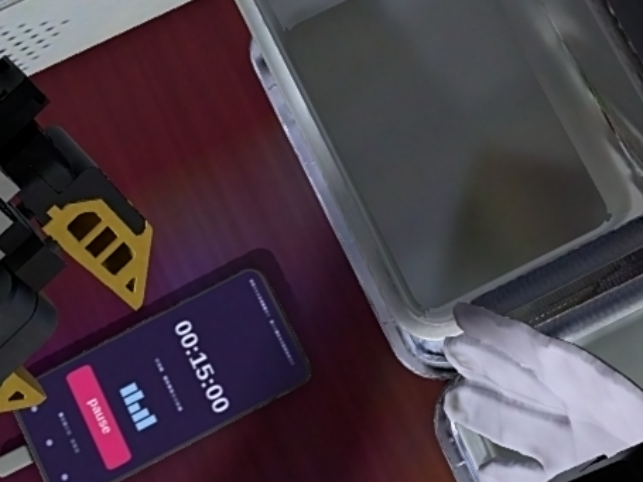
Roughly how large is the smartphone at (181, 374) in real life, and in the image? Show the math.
Actual span ≈ 16.1 cm
Edges: (32, 452), (287, 320)
Span in the image = √((287 − 32)² + (452 − 320)²) = 287 px
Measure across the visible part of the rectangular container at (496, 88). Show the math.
Actual span ≈ 16.8 cm
Edges: (311, 154), (609, 5)
Span in the image = √((609 − 311)² + (154 − 5)²) = 333 px
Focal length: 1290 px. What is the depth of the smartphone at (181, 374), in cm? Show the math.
Distance = focal length × actual span / span in the image = 1290 × 16.1 / 287 = 72.4 cm
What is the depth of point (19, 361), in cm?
35.9
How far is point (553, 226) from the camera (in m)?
0.748
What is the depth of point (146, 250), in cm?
45.0
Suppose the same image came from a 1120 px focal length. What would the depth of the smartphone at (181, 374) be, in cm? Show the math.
Distance = focal length × actual span / span in the image = 1120 × 16.1 / 287 = 62.8 cm
